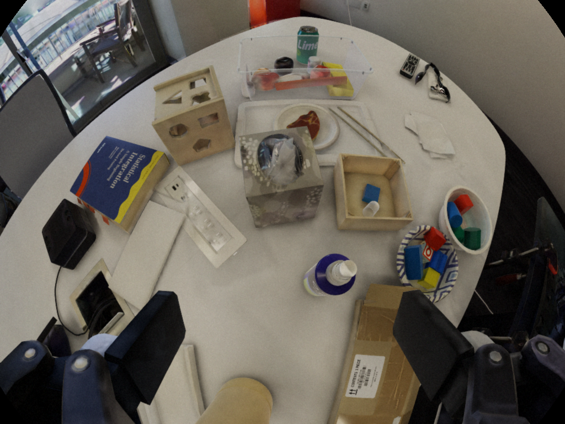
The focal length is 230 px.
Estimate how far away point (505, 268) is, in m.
1.08
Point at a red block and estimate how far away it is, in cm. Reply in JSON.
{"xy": [437, 240], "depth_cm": 35.4}
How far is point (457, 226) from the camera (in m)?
0.36
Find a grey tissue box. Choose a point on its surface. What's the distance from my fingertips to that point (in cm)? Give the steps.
Where the fingertips would meet: at (288, 300), depth: about 8.7 cm
Grey tissue box: at (281, 166), depth: about 31.2 cm
Ahead = object depth - fingertip depth = 31.2 - 8.7 = 22.5 cm
Right of the fingertips: about -0.4 cm
Down from the fingertips: about -9.8 cm
Total distance = sqrt(ahead^2 + right^2 + down^2) = sqrt(22.5^2 + (-0.4)^2 + (-9.8)^2) = 24.5 cm
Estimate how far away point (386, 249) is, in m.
0.41
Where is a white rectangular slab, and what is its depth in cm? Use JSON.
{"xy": [155, 233], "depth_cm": 40.5}
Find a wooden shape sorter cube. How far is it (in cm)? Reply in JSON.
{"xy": [197, 126], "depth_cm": 39.3}
